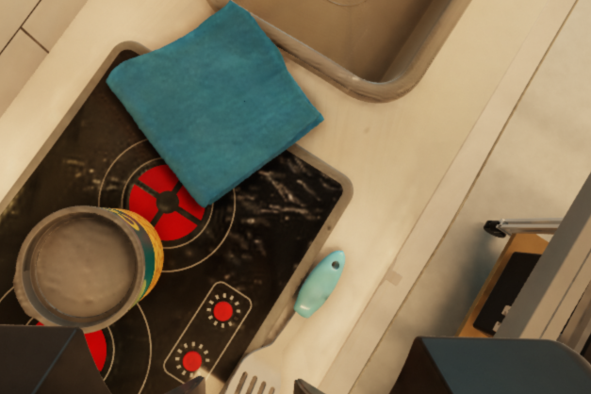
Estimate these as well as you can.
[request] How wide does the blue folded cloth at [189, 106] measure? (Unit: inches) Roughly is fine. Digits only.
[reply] 4
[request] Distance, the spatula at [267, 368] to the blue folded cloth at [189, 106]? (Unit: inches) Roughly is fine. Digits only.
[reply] 7
